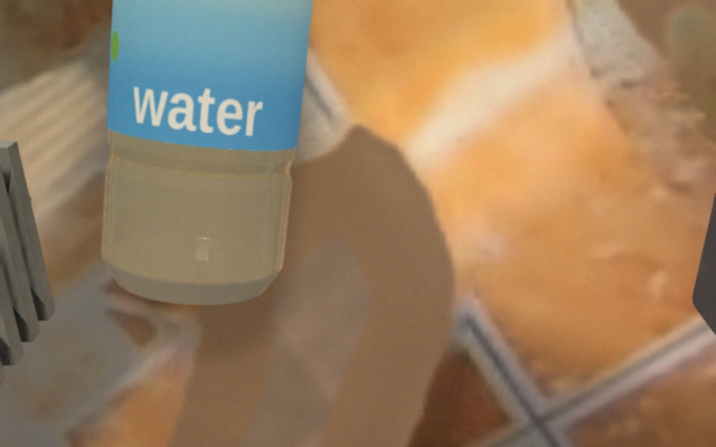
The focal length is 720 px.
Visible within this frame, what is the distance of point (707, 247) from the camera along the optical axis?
0.075 meters

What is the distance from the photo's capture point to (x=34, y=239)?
76 mm

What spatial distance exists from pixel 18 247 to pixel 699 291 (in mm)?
71

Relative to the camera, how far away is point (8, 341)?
70mm

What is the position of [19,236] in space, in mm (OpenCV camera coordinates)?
(-35, 1, 74)

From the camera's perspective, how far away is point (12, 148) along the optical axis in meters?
0.071

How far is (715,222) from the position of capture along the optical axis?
7.3cm

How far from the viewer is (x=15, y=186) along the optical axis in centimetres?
7.2

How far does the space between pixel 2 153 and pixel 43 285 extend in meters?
0.015

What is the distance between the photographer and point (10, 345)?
0.232 ft

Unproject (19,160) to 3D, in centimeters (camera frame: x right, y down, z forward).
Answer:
(-3.4, -0.6, 7.3)

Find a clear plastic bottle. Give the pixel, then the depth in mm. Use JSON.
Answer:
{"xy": [176, 182], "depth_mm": 202}

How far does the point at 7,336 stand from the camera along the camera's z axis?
7.0cm
